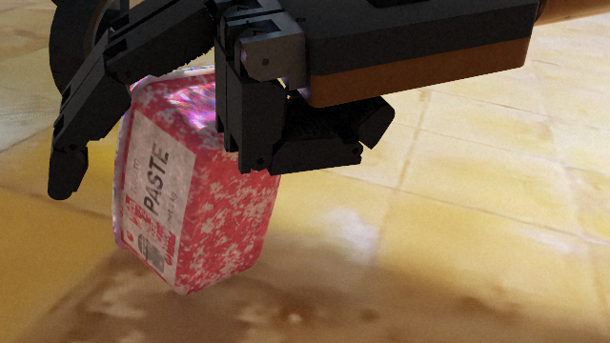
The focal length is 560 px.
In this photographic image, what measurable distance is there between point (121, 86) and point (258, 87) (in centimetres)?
8.6

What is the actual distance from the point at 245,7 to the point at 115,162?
200 mm

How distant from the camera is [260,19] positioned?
0.251 m

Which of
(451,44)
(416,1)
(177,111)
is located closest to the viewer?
(451,44)

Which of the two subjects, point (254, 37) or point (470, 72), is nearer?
point (254, 37)

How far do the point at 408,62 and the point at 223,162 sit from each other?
0.158m

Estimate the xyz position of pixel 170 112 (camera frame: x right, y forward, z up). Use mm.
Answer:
(-90, 372, 39)

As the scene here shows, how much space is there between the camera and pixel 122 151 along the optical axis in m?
0.405

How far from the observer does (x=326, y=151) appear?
282 millimetres

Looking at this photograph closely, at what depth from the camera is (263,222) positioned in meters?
0.445

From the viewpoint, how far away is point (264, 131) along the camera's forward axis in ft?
0.854

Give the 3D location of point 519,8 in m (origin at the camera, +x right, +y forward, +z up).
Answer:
(0.100, 0.261, 0.076)

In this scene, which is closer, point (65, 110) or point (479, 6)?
point (479, 6)

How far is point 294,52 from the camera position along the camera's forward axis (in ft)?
0.795

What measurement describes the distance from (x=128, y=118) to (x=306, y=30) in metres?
0.195

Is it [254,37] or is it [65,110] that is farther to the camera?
[65,110]

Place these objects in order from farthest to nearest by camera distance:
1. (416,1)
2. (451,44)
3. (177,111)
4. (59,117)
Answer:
1. (177,111)
2. (59,117)
3. (416,1)
4. (451,44)

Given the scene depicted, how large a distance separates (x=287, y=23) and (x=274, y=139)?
5.4cm

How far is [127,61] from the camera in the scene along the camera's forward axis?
11.07 inches

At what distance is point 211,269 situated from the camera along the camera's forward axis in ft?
1.409

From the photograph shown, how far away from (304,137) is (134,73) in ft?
0.309

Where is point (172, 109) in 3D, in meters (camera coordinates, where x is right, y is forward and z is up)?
(-0.089, 0.374, 0.042)

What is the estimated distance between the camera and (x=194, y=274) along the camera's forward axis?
419 mm
